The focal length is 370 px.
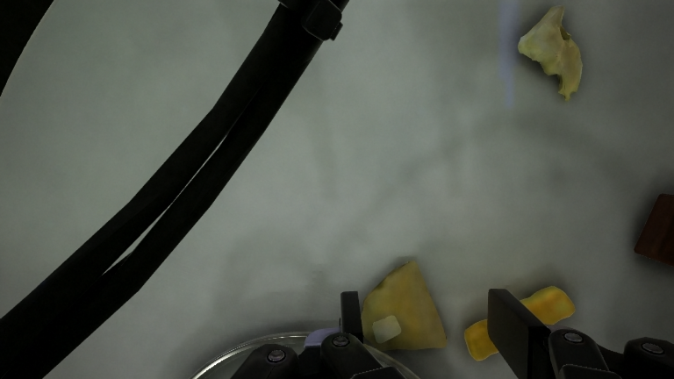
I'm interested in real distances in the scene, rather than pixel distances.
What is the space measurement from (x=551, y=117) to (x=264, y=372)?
172 millimetres

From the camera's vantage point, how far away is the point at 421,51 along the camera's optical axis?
17.8cm

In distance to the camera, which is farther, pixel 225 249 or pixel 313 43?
pixel 225 249

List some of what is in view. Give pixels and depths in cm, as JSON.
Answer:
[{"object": "flat yellowish wedge", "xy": [392, 306], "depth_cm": 18.7}]

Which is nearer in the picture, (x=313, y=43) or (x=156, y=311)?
(x=313, y=43)

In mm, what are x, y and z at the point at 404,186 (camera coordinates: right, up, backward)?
(34, 2, -186)

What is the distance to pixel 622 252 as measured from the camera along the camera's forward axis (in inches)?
7.46

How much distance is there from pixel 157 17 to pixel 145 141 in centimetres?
5.9

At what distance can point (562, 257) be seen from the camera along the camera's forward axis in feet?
0.623

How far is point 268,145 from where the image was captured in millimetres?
183

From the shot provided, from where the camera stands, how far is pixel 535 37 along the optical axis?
165mm

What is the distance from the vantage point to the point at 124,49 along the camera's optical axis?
0.584 ft

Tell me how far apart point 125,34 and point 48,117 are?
0.056 metres

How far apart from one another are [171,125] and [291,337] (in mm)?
119

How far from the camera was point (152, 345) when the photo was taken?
7.69 inches

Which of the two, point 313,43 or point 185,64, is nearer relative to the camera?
point 313,43

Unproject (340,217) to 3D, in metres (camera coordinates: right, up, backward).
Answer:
(0.002, -0.014, -0.187)

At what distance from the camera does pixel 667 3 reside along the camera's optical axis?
17.6cm
